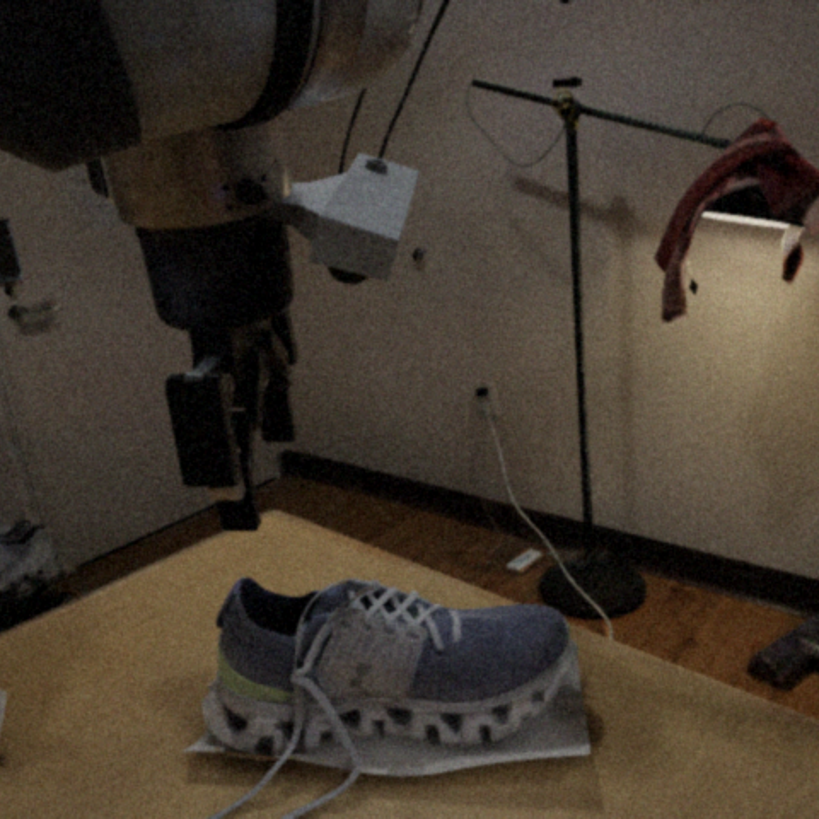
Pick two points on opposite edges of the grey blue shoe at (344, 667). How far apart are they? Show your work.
True size ≈ 24.2 cm
Edges: (218, 665), (566, 671)
Apparent size = sqrt((566 - 218)^2 + (671 - 665)^2) = 348 px
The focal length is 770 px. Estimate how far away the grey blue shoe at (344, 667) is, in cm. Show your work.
Distance = focal length * true size / apparent size = 770 * 24.2 / 348 = 53.5 cm
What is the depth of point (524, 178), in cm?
205.5
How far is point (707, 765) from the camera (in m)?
0.491
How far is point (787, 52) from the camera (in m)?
1.546
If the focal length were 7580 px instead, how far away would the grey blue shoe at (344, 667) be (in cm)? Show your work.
Distance = focal length * true size / apparent size = 7580 * 24.2 / 348 = 527.1 cm
